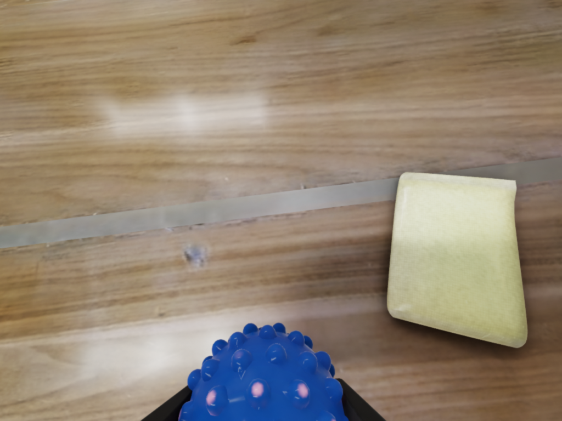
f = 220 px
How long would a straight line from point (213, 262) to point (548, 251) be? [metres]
0.246m
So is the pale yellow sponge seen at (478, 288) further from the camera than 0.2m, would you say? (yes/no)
No
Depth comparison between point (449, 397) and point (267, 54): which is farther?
Point (267, 54)
